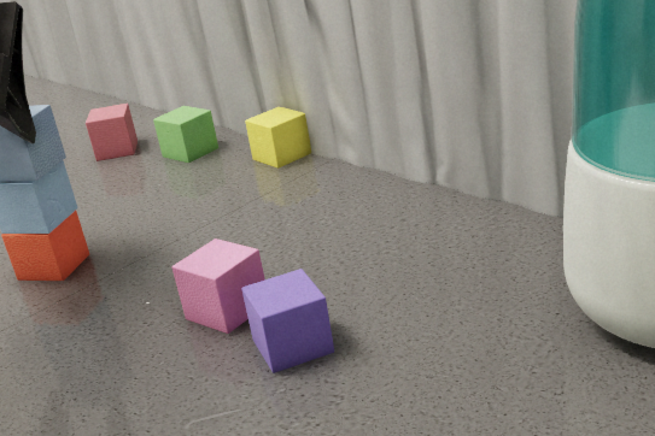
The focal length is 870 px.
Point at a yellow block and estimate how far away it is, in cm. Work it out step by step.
Location: (284, 147)
Endpoints: (249, 143), (308, 131)
Size in the image = √((308 - 249)² + (143 - 131)²) = 60 px
True size ≈ 7.4 cm
Depth = focal length · true size / size in the image = 870 · 7.4 / 60 = 107.3 cm
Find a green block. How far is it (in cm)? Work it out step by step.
Location: (181, 140)
Endpoints: (159, 141), (214, 127)
Size in the image = √((214 - 159)² + (141 - 127)²) = 57 px
True size ≈ 7.3 cm
Depth = focal length · true size / size in the image = 870 · 7.3 / 57 = 111.4 cm
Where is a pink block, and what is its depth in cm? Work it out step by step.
Location: (208, 270)
Endpoints: (201, 325), (229, 242)
Size in the image = √((229 - 201)² + (325 - 242)²) = 88 px
True size ≈ 7.6 cm
Depth = focal length · true size / size in the image = 870 · 7.6 / 88 = 75.1 cm
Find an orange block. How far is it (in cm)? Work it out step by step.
Location: (69, 243)
Endpoints: (12, 263), (85, 240)
Size in the image = √((85 - 12)² + (263 - 240)²) = 77 px
True size ≈ 7.6 cm
Depth = focal length · true size / size in the image = 870 · 7.6 / 77 = 85.9 cm
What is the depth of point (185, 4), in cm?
113.9
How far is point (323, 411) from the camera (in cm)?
62.8
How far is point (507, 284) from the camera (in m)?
0.74
